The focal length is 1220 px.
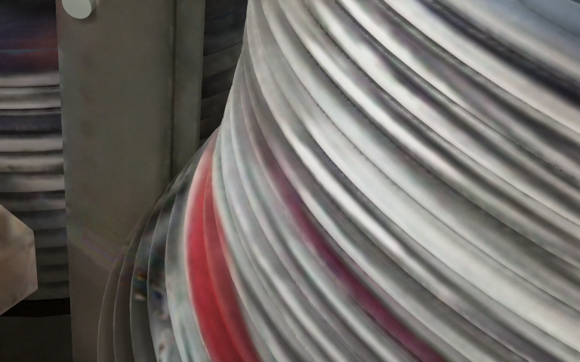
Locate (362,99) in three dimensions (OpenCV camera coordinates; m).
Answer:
(0.019, -0.021, 0.315)

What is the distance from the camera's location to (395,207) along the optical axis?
31.5cm

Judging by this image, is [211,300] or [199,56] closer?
[211,300]

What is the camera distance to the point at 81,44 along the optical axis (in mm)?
495

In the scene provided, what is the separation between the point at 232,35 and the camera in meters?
0.587

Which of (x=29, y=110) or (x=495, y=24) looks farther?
(x=29, y=110)

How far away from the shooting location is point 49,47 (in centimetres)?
55.3

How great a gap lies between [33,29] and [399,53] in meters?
0.302

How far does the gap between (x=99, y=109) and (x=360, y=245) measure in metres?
0.214

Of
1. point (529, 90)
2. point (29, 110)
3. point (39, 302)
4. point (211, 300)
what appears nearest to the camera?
point (529, 90)

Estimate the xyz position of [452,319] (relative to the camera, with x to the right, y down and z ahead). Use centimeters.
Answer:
(4.2, 3.6, 31.3)

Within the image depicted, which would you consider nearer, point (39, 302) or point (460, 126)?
point (460, 126)

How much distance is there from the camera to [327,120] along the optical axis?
337 millimetres

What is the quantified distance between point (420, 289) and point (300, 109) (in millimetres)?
63

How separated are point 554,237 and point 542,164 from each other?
17 millimetres

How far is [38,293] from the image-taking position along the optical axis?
645 mm

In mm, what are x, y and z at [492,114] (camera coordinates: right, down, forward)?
(47, -15, 283)

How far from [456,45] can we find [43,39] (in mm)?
312

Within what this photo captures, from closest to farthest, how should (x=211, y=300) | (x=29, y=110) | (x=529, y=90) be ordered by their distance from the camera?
(x=529, y=90) → (x=211, y=300) → (x=29, y=110)

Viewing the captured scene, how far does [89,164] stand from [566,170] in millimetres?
299

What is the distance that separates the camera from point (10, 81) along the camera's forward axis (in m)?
0.550

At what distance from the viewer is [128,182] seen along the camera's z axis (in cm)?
53.5
